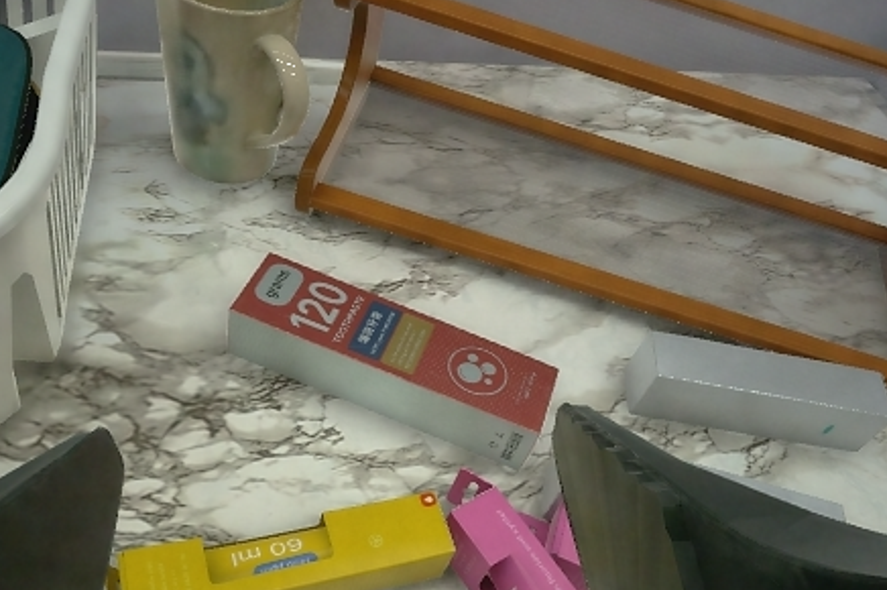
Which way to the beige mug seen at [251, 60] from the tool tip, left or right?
left
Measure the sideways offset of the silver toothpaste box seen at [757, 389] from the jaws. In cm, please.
right 24.7
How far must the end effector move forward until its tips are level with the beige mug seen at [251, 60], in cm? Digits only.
38.9
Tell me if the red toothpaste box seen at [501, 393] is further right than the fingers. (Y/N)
Y
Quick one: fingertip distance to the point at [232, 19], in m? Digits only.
0.413
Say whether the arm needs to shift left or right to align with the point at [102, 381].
left
